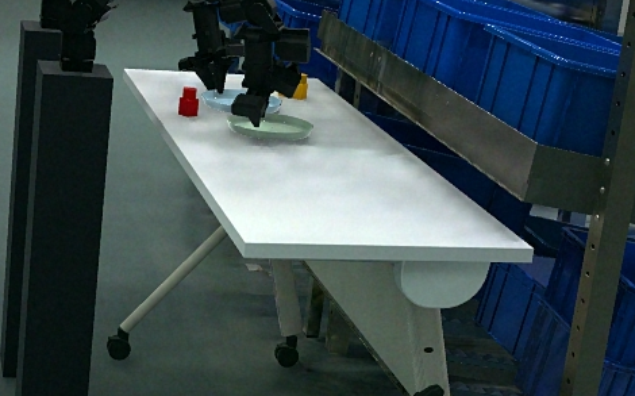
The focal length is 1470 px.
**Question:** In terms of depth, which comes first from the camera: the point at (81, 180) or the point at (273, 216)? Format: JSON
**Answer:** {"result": "point at (273, 216)"}

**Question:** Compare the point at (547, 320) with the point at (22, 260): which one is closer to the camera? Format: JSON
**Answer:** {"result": "point at (547, 320)"}

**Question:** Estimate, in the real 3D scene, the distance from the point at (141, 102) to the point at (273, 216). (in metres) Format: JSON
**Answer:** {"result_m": 0.95}

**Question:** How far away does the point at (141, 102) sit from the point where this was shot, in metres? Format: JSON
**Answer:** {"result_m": 3.36}

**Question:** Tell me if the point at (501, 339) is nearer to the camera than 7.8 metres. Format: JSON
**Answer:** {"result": true}

